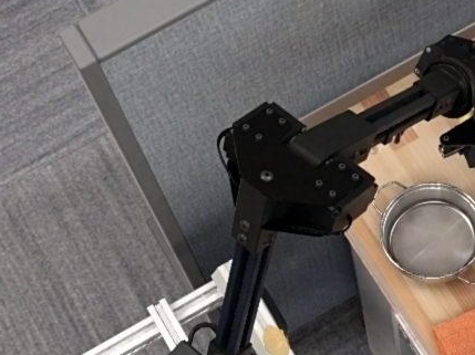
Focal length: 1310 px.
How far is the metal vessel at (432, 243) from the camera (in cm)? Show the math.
Actual size ≈ 9.7 cm
Edge pixels: (432, 182), (432, 283)
Size in pixels = 283 - 182 = 101 px
Distance from the camera = focal length * actual size / size in pixels = 1310 * 9.7 / 101 = 125.8 cm
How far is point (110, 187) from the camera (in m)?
1.966
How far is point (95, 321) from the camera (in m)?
1.888
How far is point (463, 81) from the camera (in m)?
1.007
